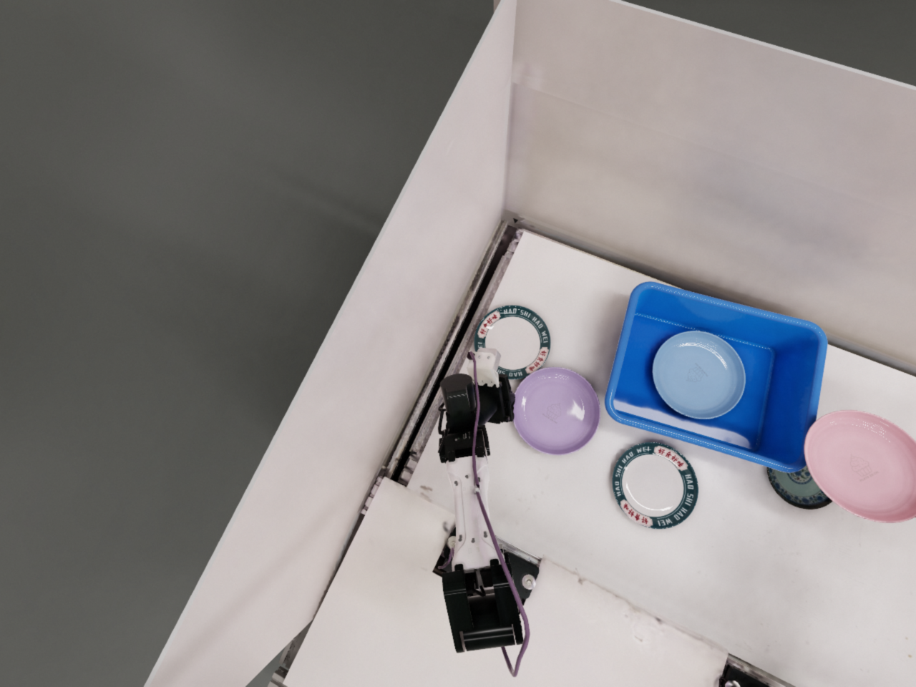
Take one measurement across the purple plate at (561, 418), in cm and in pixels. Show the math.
True size ≈ 19.8 cm
Edge pixels: (556, 367), (556, 454)
Apparent size = 454 - 367 = 87 px
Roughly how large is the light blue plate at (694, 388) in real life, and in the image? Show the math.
True size ≈ 19.9 cm
Edge pixels: (652, 374), (745, 374)
Apparent size = 745 - 652 = 93 px
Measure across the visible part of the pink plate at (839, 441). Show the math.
True size ≈ 19.7 cm
Edge pixels: (859, 410), (859, 517)
Apparent size = 517 - 410 = 107 px
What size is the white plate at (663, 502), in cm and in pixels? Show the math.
True size ≈ 18.1 cm
Edge pixels: (626, 514), (684, 456)
Apparent size = √((684 - 626)² + (514 - 456)²) = 82 px
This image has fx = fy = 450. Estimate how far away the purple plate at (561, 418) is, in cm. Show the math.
Distance from the camera = focal length · true size / apparent size = 450 · 19.8 / 87 = 102.4 cm
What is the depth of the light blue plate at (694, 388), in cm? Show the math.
Distance from the camera = focal length · true size / apparent size = 450 · 19.9 / 93 = 96.3 cm
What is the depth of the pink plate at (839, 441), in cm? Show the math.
Distance from the camera = focal length · true size / apparent size = 450 · 19.7 / 107 = 82.9 cm
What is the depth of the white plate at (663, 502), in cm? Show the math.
Distance from the camera = focal length · true size / apparent size = 450 · 18.1 / 82 = 99.3 cm
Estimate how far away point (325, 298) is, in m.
1.978
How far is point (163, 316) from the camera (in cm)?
202.1
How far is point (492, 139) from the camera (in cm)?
79.6
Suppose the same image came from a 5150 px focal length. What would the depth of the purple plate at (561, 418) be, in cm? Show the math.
Distance from the camera = focal length · true size / apparent size = 5150 · 19.8 / 87 = 1172.1 cm
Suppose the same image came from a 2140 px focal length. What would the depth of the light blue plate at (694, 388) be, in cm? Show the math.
Distance from the camera = focal length · true size / apparent size = 2140 · 19.9 / 93 = 457.9 cm
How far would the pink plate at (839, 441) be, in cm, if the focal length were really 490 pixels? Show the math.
Distance from the camera = focal length · true size / apparent size = 490 · 19.7 / 107 = 90.2 cm
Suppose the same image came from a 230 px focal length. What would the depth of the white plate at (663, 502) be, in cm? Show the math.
Distance from the camera = focal length · true size / apparent size = 230 · 18.1 / 82 = 50.8 cm
